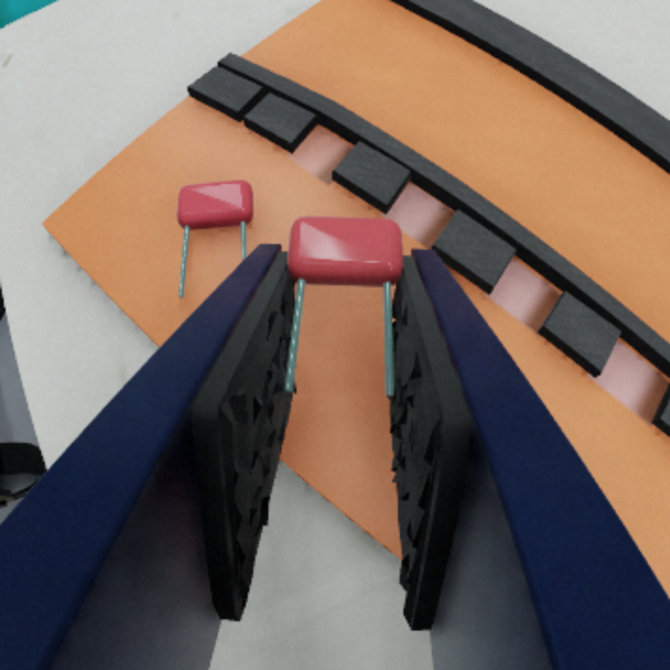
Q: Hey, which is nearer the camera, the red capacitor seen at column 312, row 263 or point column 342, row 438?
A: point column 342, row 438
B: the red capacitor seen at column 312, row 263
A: B
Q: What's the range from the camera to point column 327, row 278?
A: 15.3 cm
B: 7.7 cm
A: B
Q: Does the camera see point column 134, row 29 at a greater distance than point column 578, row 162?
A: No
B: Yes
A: B
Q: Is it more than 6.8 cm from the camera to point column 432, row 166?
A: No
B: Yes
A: B
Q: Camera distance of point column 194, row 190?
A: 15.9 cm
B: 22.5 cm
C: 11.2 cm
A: C
